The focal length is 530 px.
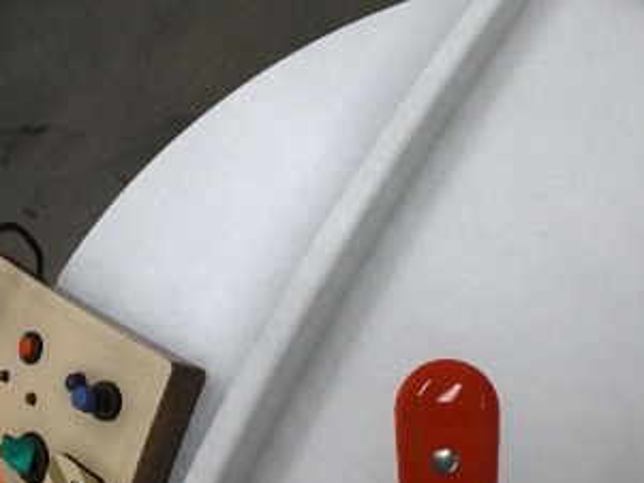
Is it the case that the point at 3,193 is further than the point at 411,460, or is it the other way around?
the point at 3,193

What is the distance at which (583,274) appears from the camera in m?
0.18

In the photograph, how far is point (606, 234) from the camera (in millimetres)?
187

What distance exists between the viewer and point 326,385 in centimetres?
19.7

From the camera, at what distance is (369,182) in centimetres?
19.2

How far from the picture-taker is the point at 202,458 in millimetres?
174

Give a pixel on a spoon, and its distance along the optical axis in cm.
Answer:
(452,473), 8.0 cm

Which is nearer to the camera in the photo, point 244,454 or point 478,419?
point 478,419

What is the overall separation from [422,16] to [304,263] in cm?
15.1

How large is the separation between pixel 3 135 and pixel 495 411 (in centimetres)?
176.8

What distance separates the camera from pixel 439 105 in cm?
20.4

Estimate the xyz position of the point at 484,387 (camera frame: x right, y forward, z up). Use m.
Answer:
(0.026, 0.081, -0.024)

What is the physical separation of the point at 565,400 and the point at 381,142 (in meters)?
0.12

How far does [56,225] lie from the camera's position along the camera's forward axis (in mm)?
1254

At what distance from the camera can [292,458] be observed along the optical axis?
0.19 metres

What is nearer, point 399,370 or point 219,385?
point 399,370

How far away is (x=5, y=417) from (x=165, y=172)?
0.458 feet

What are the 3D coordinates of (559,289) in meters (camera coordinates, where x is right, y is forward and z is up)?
(0.090, 0.185, -0.017)
